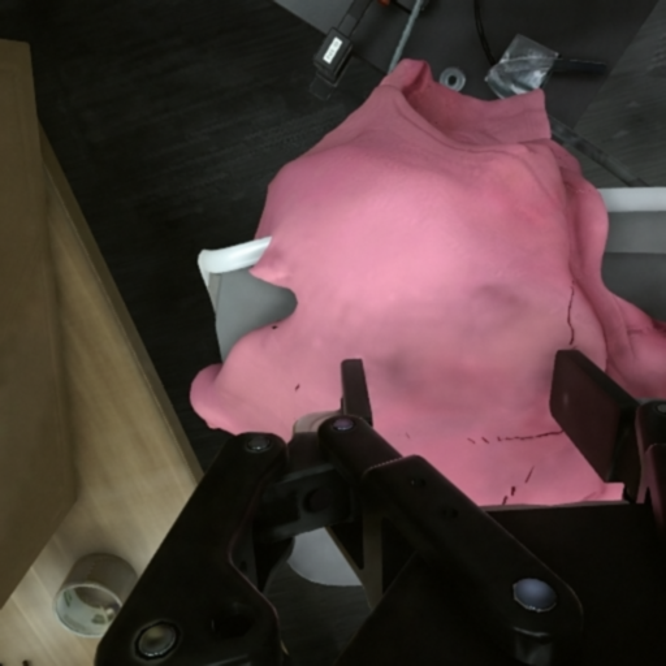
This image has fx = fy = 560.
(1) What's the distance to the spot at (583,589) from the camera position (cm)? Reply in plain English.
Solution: 8.1 cm.
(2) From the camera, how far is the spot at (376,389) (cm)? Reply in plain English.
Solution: It's 19.0 cm away.
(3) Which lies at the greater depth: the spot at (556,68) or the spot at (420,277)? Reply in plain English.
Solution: the spot at (556,68)
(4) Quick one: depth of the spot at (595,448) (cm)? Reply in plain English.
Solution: 14.3 cm.
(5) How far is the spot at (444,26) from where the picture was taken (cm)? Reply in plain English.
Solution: It's 43.2 cm away.
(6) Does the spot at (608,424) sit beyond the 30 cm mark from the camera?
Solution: No.
